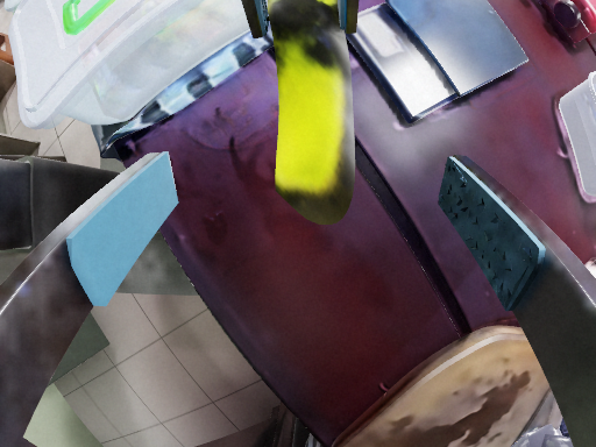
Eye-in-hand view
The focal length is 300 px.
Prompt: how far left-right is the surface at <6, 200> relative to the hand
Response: 0.390 meters to the left.

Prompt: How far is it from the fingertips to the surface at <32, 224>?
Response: 0.428 meters away.

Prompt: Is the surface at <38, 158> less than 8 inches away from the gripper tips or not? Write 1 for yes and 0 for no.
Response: 0

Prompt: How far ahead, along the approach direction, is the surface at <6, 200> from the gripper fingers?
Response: 0.124 meters ahead.

